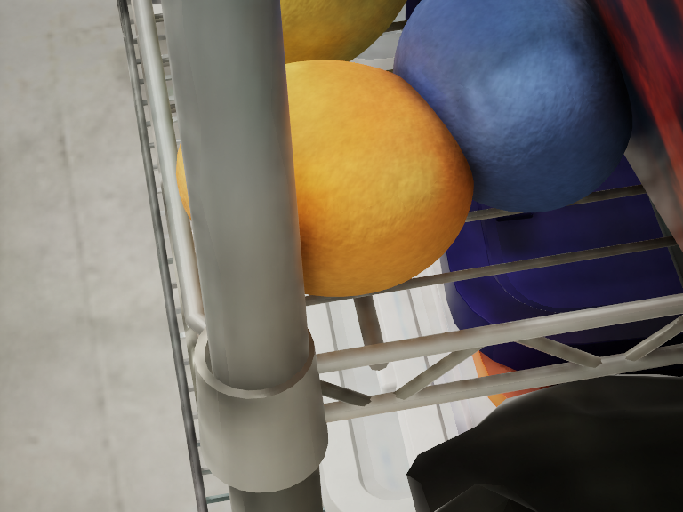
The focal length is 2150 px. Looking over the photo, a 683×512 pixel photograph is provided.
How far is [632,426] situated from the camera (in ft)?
2.943

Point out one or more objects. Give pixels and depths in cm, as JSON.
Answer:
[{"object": "blue ball", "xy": [550, 70], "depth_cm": 52.9}]

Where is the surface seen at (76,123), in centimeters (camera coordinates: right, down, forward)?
(-19.7, -9.9, 159.7)

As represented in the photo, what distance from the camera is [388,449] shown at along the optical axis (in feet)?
3.340

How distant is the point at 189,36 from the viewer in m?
0.446

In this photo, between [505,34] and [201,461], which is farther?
[201,461]

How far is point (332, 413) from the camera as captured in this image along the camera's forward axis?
56.1 cm

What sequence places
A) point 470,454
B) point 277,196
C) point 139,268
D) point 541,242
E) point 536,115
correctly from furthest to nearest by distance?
point 139,268 > point 541,242 > point 470,454 > point 536,115 > point 277,196

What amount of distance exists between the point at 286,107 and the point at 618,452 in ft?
1.466

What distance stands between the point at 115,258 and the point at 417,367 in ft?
1.706

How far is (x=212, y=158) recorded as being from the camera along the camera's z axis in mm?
472

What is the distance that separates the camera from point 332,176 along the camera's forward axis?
0.518 m

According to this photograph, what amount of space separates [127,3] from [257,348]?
3.278 ft

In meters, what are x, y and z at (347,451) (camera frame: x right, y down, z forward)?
(0.003, 0.092, 1.012)

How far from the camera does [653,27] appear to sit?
19.72 inches

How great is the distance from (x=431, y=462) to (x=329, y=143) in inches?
15.89

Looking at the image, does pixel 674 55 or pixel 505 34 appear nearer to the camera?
pixel 674 55

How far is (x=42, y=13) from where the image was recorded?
5.515 feet
